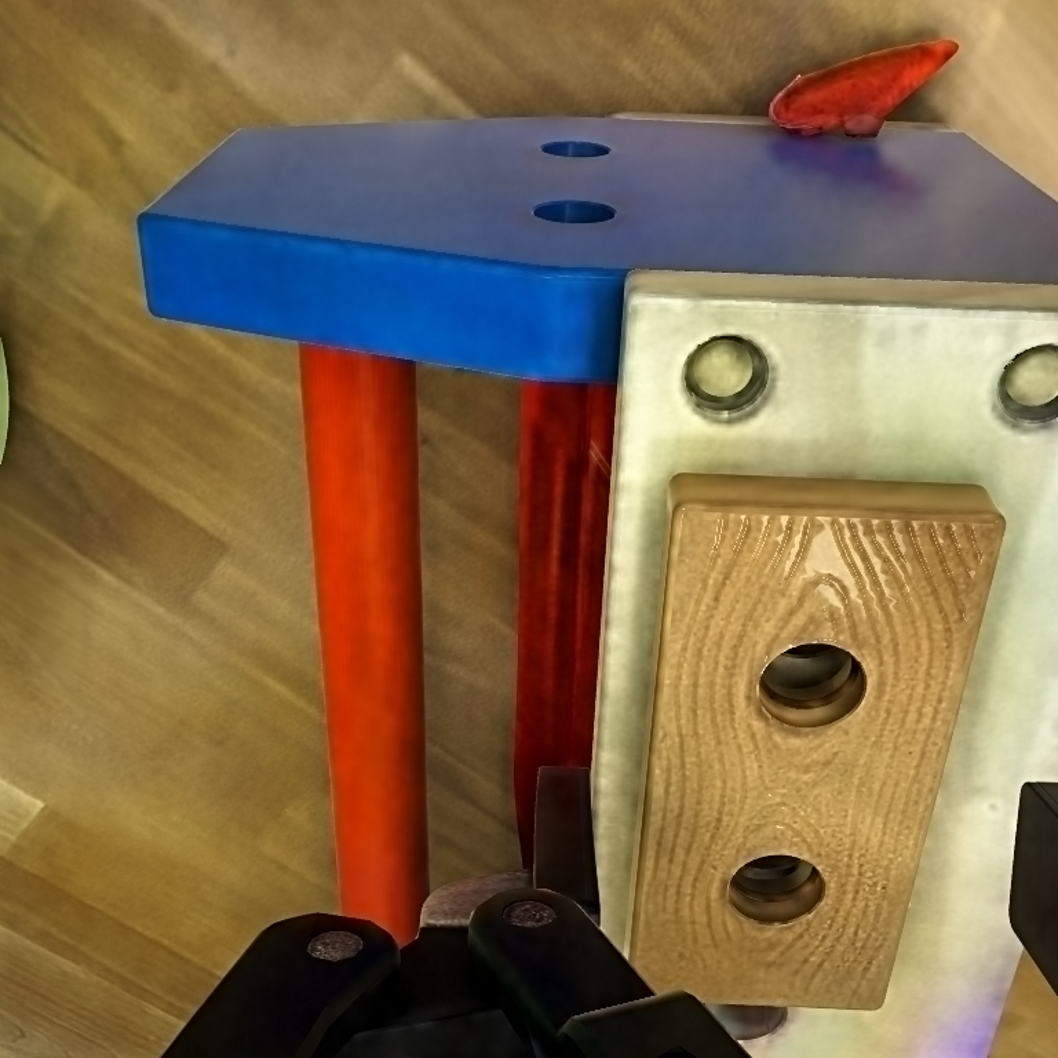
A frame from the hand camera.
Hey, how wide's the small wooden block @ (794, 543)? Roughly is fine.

4 centimetres

